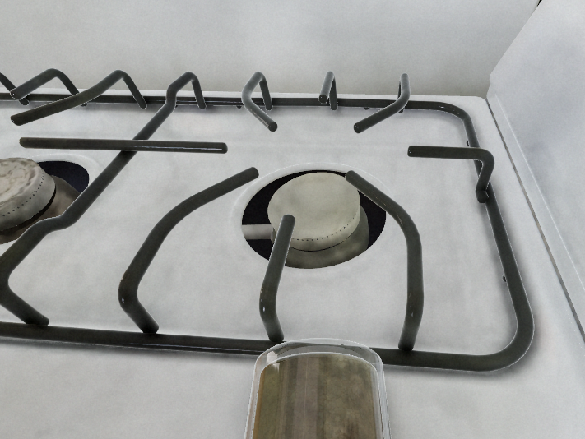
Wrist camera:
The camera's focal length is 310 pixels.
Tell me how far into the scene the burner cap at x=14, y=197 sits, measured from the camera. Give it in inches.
Estimated at 10.1 in.

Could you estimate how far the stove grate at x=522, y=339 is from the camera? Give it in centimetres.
Somewhere near 10.8 cm.

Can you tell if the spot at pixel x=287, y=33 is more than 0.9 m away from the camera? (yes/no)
no

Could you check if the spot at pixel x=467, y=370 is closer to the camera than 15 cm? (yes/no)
yes

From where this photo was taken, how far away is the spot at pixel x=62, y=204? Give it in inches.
Looks like 11.0 in.

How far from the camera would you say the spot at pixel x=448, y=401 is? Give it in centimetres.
That's 9.9 cm.

